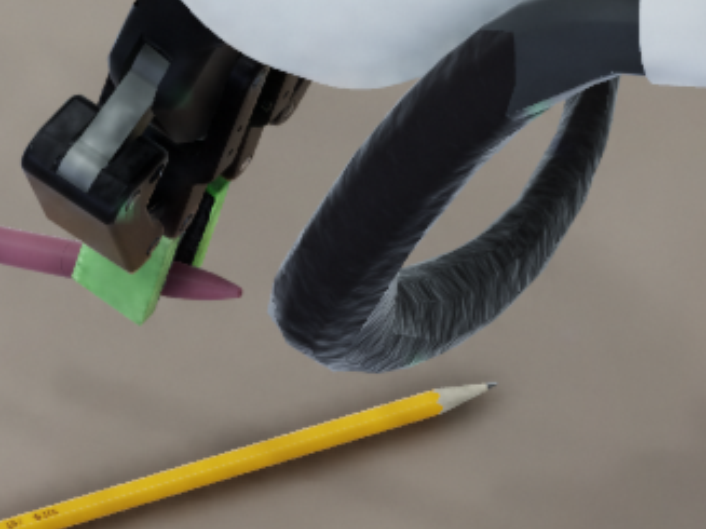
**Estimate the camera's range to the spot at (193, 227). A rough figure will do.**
Looks like 1.2 metres.

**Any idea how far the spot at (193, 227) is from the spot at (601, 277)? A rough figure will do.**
Close to 0.2 metres.

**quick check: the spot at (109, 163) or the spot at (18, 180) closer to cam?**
The spot at (109, 163).

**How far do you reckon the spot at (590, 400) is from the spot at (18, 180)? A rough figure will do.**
Estimated: 0.2 metres.

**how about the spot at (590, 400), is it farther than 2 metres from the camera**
No.

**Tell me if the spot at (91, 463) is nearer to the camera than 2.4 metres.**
Yes.

